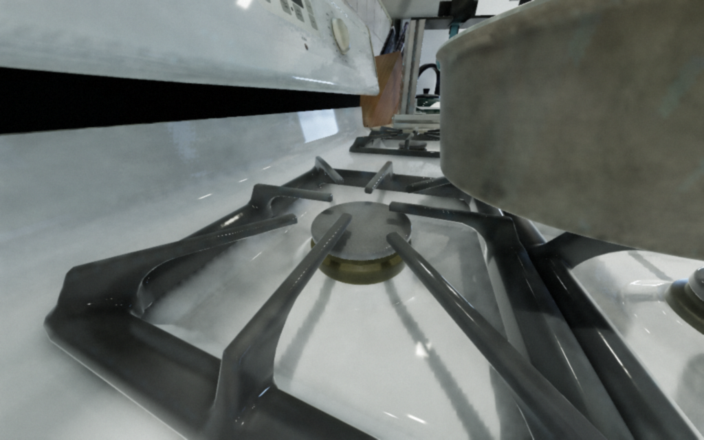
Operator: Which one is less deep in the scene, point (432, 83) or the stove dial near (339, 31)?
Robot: The stove dial near (339, 31)
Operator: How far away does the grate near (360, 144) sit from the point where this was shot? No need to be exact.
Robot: 0.42 m
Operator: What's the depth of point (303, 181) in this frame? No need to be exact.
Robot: 0.25 m
